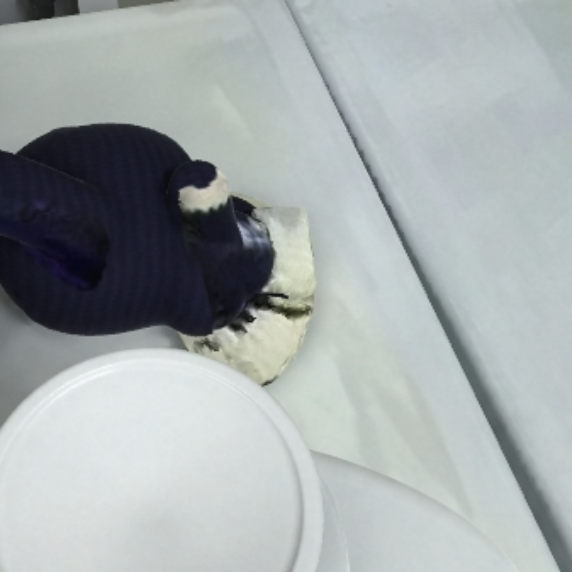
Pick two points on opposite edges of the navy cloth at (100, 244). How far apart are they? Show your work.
Real size ≈ 12.4 cm
Edges: (77, 333), (133, 124)
Size in pixels = √((133 - 77)² + (333 - 124)²) = 216 px
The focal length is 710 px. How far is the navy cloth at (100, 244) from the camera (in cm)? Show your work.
Distance = focal length × real size / size in pixels = 710 × 12.4 / 216 = 40.8 cm
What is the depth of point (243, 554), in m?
0.09
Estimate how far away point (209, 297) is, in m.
0.38
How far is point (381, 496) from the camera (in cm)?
15.4
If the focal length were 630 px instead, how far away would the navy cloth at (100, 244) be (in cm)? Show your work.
Distance = focal length × real size / size in pixels = 630 × 12.4 / 216 = 36.2 cm
